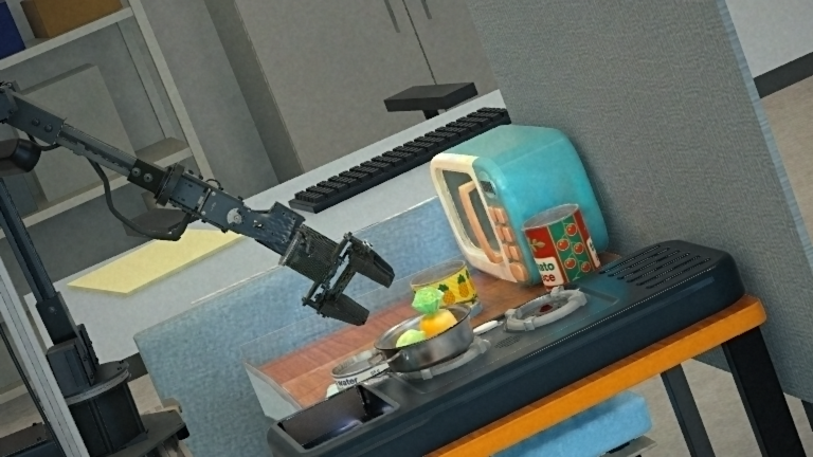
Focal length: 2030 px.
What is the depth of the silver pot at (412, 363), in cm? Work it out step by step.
Real size: about 10.3 cm
Opposite edges: (368, 359), (470, 324)
Size in the image = sqrt((470 - 368)^2 + (359 - 324)^2) = 108 px
Depth = focal length * real size / size in the image = 2030 * 10.3 / 108 = 193.6 cm
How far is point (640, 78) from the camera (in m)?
2.005
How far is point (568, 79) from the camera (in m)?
2.196
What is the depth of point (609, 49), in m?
2.050
